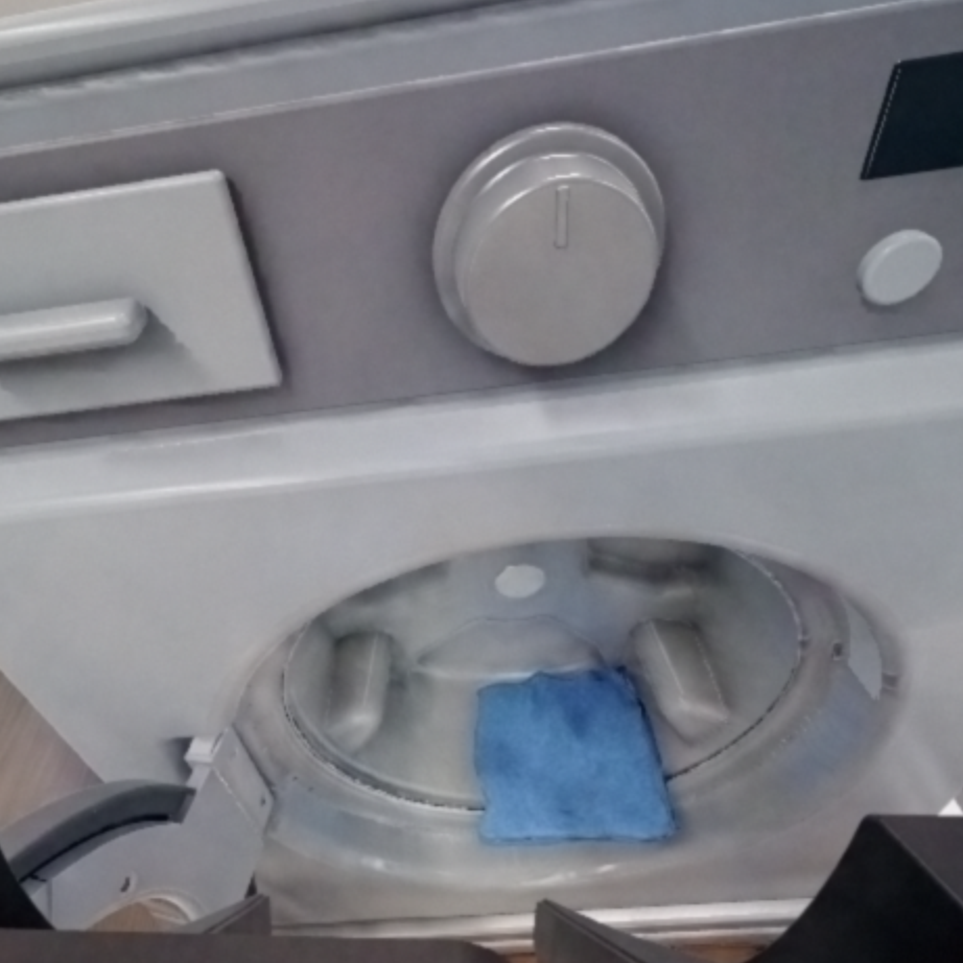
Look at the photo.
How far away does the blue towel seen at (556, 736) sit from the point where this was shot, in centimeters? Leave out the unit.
37.5
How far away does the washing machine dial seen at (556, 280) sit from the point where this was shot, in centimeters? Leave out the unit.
13.0
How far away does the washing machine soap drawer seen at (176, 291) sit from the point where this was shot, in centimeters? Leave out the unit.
14.5
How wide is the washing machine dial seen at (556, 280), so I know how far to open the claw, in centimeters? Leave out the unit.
4.5
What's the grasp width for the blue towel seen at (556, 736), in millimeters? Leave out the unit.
101
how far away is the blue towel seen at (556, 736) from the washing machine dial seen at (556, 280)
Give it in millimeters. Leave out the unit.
307
